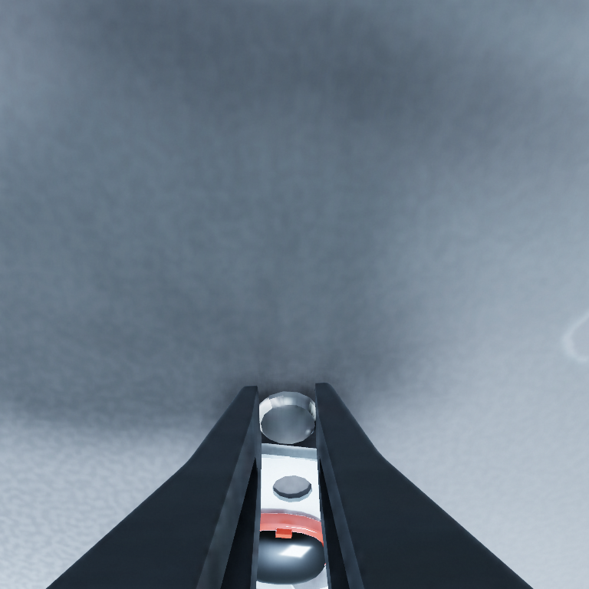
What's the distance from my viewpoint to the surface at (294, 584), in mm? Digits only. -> 154
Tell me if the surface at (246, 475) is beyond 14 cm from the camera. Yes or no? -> No
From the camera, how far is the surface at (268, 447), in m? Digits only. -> 0.127
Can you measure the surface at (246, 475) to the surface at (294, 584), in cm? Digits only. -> 8.2
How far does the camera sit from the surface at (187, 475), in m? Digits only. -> 0.076
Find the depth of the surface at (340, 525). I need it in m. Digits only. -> 0.072
